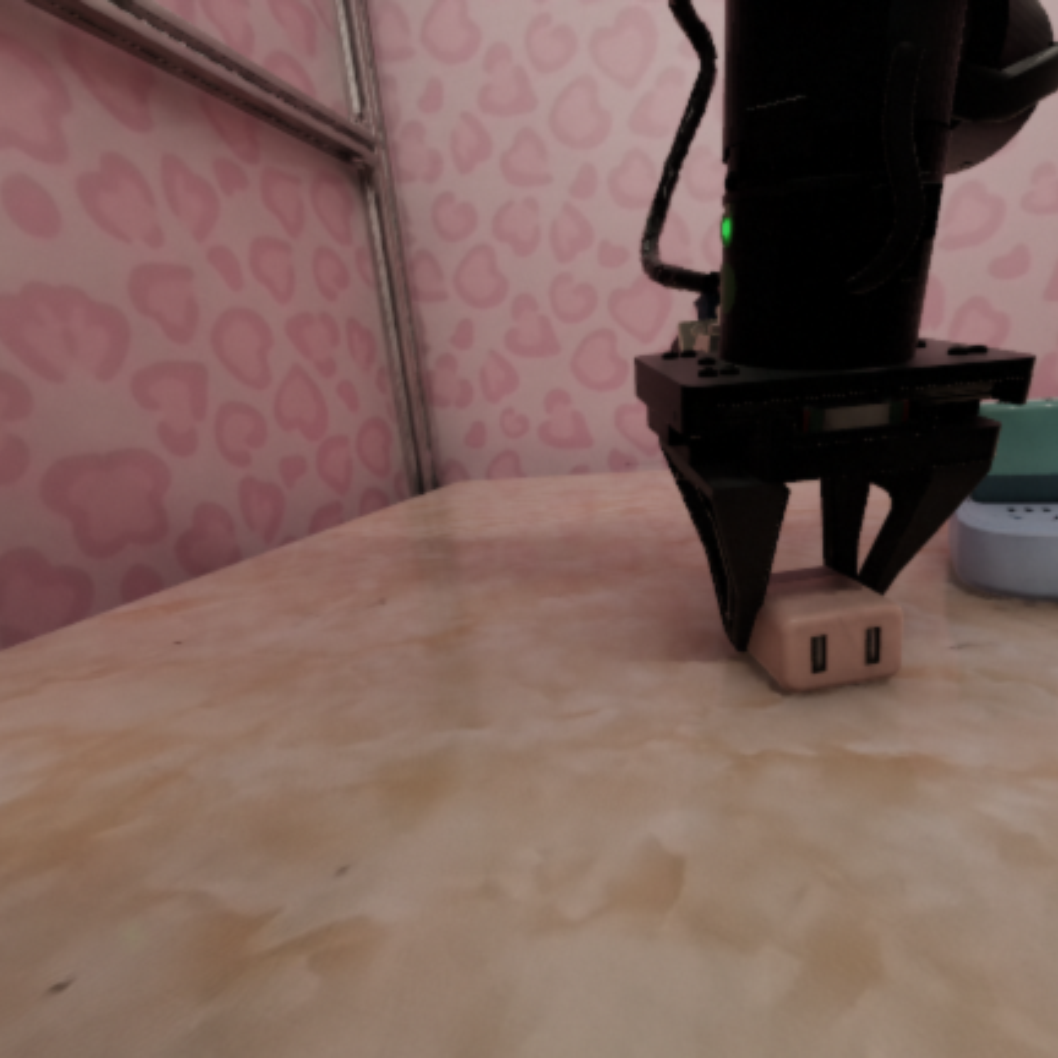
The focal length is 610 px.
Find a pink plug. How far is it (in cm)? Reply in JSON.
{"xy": [831, 650], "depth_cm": 19.0}
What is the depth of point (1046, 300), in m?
0.611
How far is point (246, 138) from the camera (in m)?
0.565
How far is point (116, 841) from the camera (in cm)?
15.4
